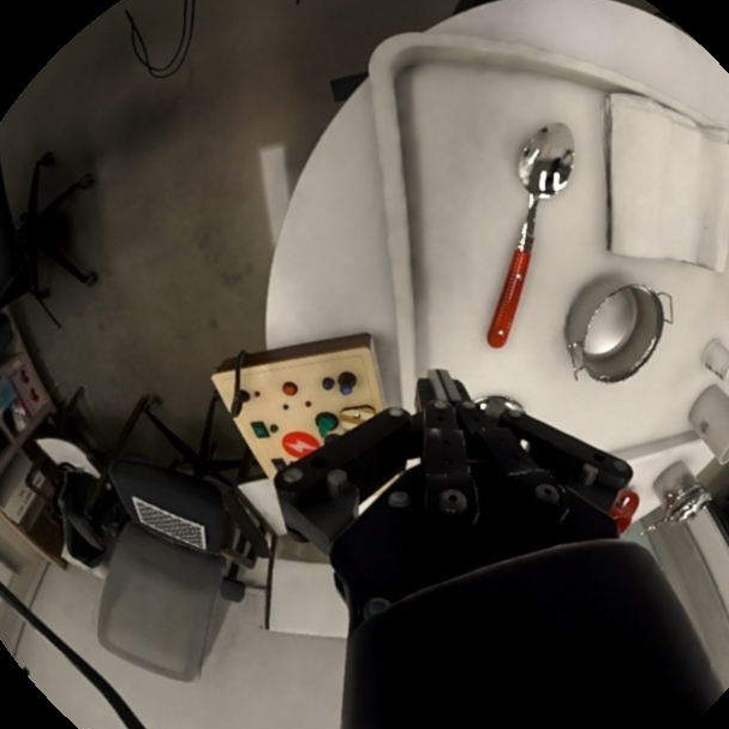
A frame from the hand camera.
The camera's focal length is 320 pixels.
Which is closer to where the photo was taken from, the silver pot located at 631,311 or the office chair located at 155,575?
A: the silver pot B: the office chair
A
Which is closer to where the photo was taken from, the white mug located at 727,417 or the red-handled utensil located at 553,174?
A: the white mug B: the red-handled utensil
B
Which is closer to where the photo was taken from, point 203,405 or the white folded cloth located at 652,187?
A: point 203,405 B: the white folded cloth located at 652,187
B
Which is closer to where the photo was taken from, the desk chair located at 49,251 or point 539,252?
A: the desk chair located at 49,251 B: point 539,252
B
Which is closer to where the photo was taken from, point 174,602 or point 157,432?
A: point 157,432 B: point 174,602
B
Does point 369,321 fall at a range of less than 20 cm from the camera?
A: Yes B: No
B
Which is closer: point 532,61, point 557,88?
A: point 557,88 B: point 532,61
B
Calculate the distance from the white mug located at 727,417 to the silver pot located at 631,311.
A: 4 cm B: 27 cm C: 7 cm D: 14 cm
B
